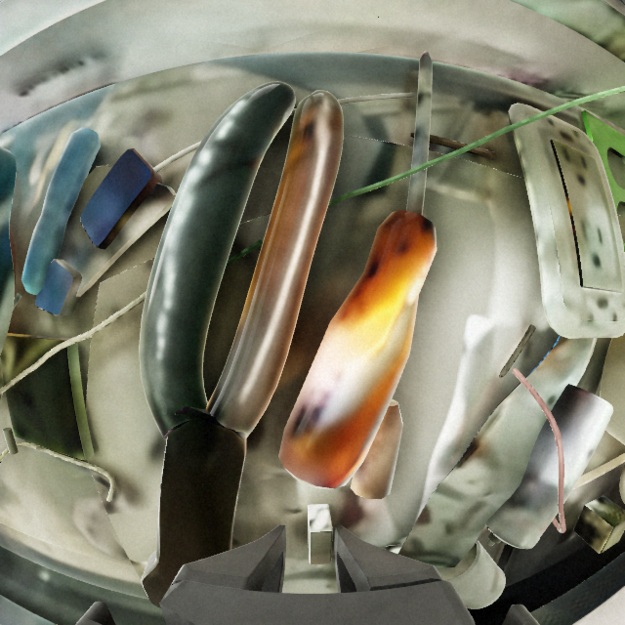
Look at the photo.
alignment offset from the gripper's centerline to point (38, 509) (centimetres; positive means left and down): [18.4, 2.7]
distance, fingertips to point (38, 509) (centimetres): 18.6
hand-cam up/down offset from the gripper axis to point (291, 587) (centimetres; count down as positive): 5.1
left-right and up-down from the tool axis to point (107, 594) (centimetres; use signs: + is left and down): [15.5, 10.9]
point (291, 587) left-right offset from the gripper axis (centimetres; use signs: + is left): 1.1
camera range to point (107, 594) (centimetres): 13.9
